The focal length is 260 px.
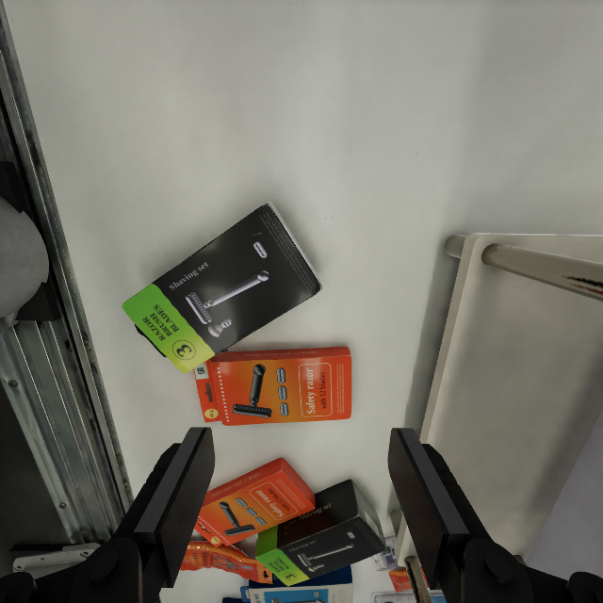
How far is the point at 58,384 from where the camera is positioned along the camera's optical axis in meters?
0.370

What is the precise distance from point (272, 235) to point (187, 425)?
317mm

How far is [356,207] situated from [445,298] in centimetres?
15.9

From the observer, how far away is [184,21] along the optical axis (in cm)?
23.4

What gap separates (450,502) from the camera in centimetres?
7.2

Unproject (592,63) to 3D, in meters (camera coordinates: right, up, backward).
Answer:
(0.275, 0.225, -0.250)

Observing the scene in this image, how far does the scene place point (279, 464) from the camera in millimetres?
401

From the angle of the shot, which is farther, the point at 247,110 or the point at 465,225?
the point at 465,225

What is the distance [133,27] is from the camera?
0.235 meters

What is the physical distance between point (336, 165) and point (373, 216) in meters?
0.066

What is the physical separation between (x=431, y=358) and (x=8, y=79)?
1.826ft

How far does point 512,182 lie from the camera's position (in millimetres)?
285

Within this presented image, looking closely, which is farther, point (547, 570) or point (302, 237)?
point (547, 570)

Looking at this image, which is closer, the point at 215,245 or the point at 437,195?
the point at 215,245

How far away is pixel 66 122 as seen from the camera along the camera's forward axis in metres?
0.259

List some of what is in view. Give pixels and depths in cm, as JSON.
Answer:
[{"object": "orange razor box", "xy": [298, 377], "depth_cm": 33.4}]

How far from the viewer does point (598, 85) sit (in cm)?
25.6

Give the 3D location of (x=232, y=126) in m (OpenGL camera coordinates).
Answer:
(-0.069, 0.173, -0.262)
